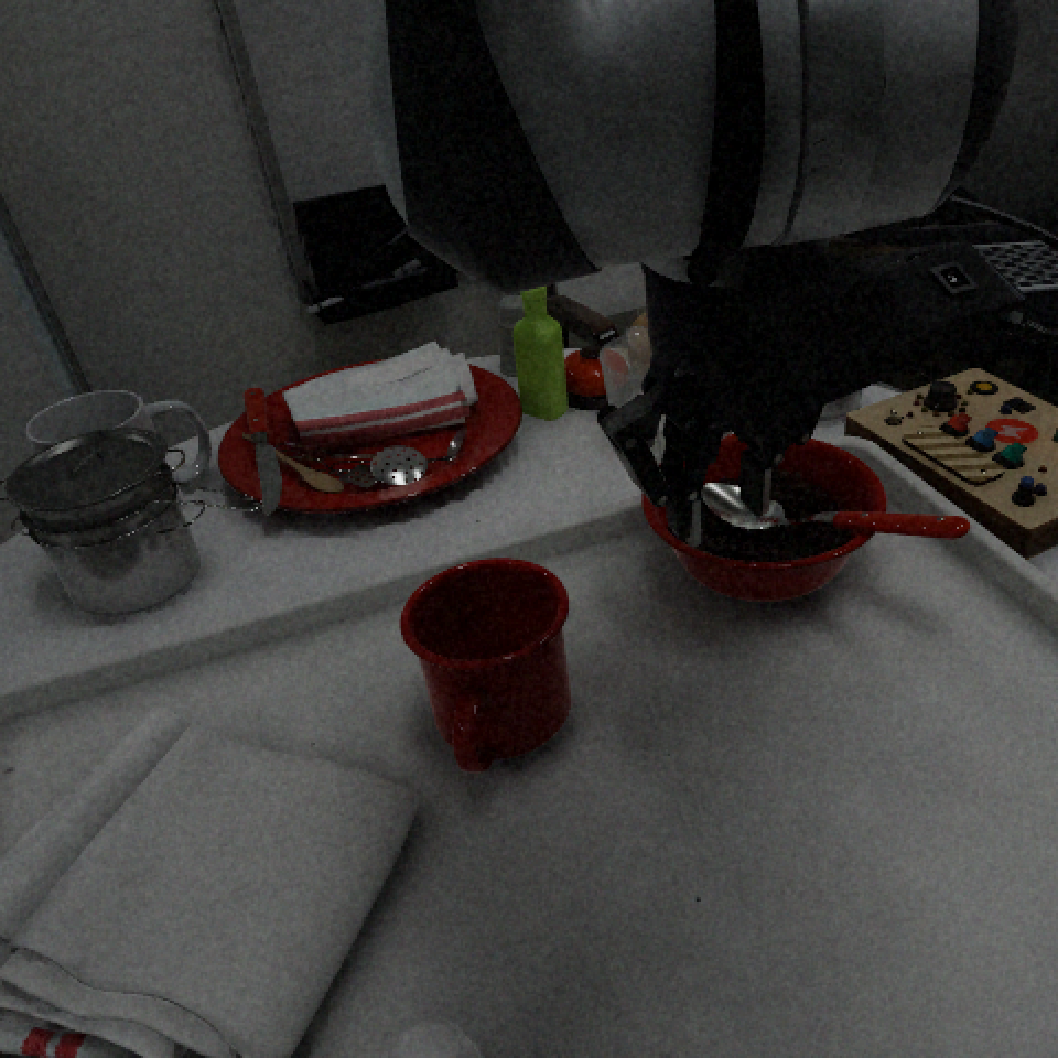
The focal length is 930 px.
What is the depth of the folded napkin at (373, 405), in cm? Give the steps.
True size ≈ 16.2 cm
Opposite edges: (297, 429), (471, 375)
Size in the image = √((471 - 297)² + (429 - 375)²) = 182 px
Distance from the camera = focal length · true size / size in the image = 930 · 16.2 / 182 = 82.8 cm
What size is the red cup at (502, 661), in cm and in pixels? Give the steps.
True size ≈ 11.4 cm
Opposite edges: (465, 562), (536, 749)
Size in the image = √((536 - 465)² + (749 - 562)²) = 200 px
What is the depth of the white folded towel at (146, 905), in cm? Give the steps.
True size ≈ 17.0 cm
Opposite edges: (0, 861), (341, 965)
Size in the image = √((341 - 0)² + (965 - 861)²) = 357 px
Distance from the camera = focal length · true size / size in the image = 930 · 17.0 / 357 = 44.3 cm
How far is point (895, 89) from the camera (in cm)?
23.5
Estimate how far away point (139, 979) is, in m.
0.40
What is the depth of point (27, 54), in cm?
119.4
